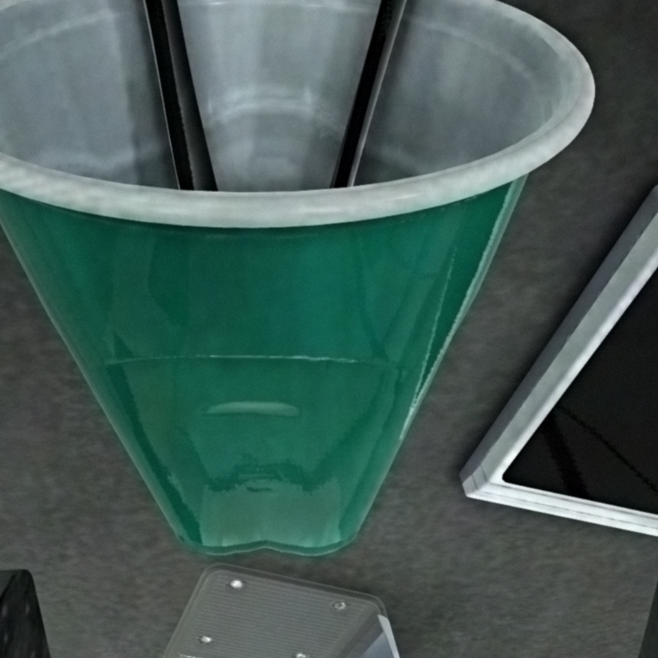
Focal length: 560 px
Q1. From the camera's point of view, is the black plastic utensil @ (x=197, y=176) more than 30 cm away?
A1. No

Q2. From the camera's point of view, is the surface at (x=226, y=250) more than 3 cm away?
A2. Yes

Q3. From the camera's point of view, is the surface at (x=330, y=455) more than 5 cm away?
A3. Yes

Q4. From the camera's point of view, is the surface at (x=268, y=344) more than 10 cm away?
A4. No

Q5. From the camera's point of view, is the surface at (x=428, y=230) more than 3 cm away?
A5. Yes

